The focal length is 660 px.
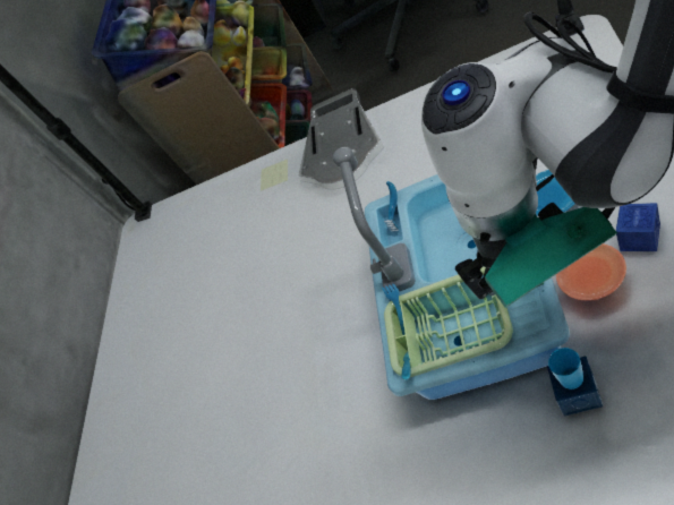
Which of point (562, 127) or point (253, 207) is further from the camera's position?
point (253, 207)

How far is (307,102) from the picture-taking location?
8.102 ft

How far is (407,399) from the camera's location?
3.367 ft

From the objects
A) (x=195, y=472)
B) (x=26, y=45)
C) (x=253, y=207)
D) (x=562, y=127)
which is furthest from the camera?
(x=26, y=45)

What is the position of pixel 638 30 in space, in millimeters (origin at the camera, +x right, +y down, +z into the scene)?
(220, -163, 480)

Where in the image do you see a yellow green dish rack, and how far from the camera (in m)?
(401, 345), 0.993 m

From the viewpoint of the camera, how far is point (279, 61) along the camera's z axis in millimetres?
2379

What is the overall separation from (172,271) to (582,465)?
975mm

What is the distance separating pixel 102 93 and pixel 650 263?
65.93 inches

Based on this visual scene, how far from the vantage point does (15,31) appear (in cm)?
177.2

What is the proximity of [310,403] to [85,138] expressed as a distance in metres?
1.167

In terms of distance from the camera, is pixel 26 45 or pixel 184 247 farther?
pixel 26 45

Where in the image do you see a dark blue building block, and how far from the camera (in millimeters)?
[570, 404], 872 millimeters

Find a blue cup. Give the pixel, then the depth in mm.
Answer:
[561,367], 868 mm

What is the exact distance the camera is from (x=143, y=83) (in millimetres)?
1805

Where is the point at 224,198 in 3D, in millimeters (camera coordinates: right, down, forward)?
(-262, -125, 1555)

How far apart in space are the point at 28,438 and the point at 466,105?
1.042 m

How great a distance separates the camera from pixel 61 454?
1259 mm

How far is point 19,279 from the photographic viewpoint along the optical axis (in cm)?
132.1

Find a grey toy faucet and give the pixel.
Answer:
[392,271]

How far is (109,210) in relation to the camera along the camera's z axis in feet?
5.452
